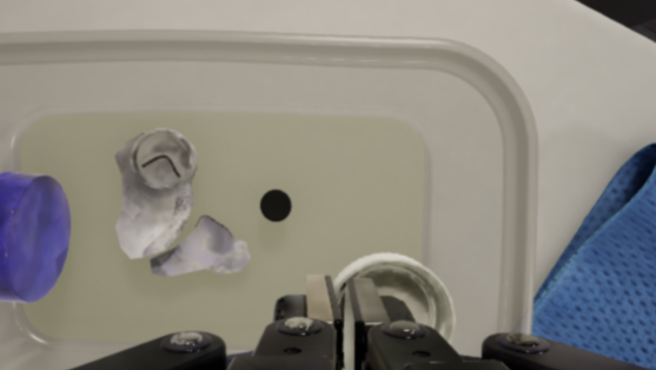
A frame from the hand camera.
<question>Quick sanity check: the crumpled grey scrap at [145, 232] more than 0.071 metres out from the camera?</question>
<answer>yes</answer>
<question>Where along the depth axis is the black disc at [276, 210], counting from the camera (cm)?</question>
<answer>17.1 centimetres</answer>
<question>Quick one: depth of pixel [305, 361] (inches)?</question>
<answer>2.4 inches</answer>
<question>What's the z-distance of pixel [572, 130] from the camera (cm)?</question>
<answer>18.6 centimetres</answer>
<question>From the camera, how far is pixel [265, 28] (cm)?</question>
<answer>18.0 centimetres</answer>
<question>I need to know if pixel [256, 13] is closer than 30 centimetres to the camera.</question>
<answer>yes</answer>
